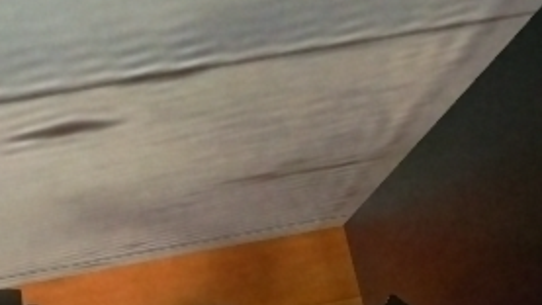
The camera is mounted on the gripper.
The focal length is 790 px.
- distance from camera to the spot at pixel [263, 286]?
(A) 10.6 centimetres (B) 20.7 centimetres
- (B) 20.7 centimetres
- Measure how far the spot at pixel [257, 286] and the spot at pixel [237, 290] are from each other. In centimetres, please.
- 0.5 centimetres
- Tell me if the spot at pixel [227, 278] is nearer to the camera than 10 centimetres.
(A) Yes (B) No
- (B) No
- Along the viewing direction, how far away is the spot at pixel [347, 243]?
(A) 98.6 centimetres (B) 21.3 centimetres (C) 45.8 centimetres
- (B) 21.3 centimetres
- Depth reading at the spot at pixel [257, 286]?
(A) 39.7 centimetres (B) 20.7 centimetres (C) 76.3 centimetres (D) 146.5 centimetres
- (B) 20.7 centimetres
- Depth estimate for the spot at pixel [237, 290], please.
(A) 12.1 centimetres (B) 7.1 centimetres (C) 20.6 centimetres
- (C) 20.6 centimetres
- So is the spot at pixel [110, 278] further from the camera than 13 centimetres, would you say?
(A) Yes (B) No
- (A) Yes
